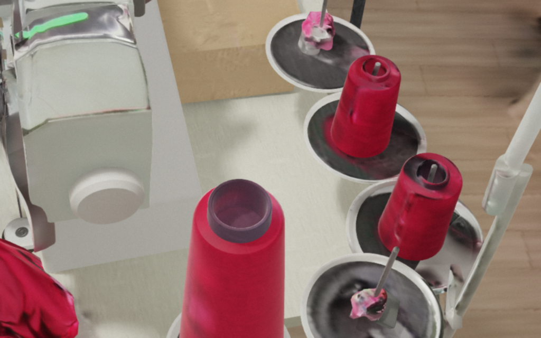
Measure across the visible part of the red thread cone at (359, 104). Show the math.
True size ≈ 5.7 cm
Endpoints: (339, 99), (394, 113)
Size in the image = √((394 - 339)² + (113 - 99)²) = 57 px
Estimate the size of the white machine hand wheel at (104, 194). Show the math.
True size ≈ 6.3 cm
Endpoints: (69, 201), (143, 188)
Size in the image = √((143 - 69)² + (201 - 188)²) = 75 px
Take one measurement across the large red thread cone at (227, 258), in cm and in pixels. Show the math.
True size ≈ 6.8 cm
Endpoints: (187, 258), (284, 259)
Size in the image = √((284 - 187)² + (259 - 258)²) = 97 px
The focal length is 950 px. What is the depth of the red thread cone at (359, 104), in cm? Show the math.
Distance = focal length · true size / size in the image = 950 · 5.7 / 57 = 95.0 cm
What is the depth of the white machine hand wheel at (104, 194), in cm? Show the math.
Distance = focal length · true size / size in the image = 950 · 6.3 / 75 = 79.8 cm
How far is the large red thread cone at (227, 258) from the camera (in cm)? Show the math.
Distance = focal length · true size / size in the image = 950 · 6.8 / 97 = 66.6 cm
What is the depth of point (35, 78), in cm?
77.7
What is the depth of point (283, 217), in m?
0.642
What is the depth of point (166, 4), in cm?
115.9
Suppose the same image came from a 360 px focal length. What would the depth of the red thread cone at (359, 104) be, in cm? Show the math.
Distance = focal length · true size / size in the image = 360 · 5.7 / 57 = 36.0 cm
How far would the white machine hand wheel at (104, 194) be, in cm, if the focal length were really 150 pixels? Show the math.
Distance = focal length · true size / size in the image = 150 · 6.3 / 75 = 12.6 cm
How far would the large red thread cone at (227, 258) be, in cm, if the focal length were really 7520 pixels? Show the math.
Distance = focal length · true size / size in the image = 7520 · 6.8 / 97 = 527.2 cm
